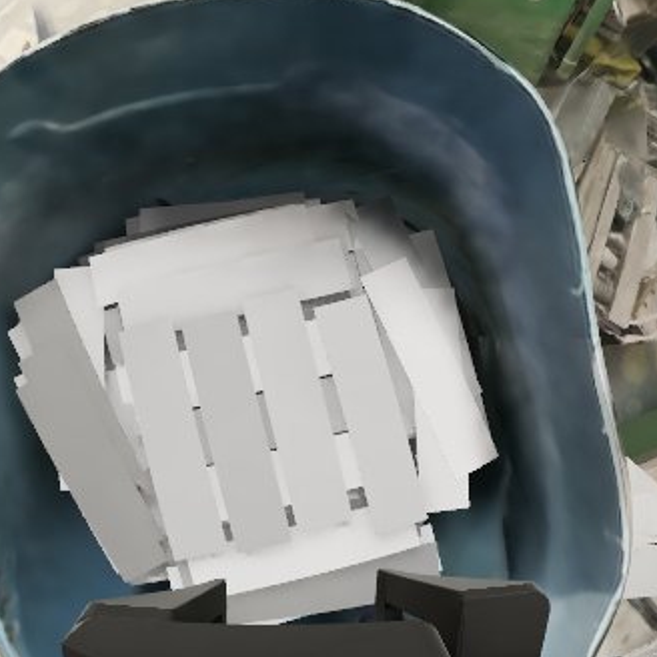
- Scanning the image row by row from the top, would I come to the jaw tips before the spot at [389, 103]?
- No.
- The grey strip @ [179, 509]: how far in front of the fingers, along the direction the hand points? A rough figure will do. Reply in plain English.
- The along-axis distance from the fingertips to the grey strip @ [179, 509] works out to 0.16 m.
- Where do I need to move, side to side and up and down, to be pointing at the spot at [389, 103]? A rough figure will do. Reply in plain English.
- The end effector points straight at the spot at [389, 103] after shifting 0.05 m right and 0.21 m up.
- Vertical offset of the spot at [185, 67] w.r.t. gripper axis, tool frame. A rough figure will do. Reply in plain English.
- In tool coordinates, the vertical delta from the gripper's pointing axis to the spot at [185, 67] is 0.23 m up.
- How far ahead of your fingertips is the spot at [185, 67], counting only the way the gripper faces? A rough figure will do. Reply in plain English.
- Ignoring sideways offset, the spot at [185, 67] is ahead of the fingertips along the gripper's axis by 0.10 m.
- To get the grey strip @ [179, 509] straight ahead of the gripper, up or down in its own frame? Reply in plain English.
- To aim directly at the grey strip @ [179, 509], the end effector must shift, in its own frame, down.
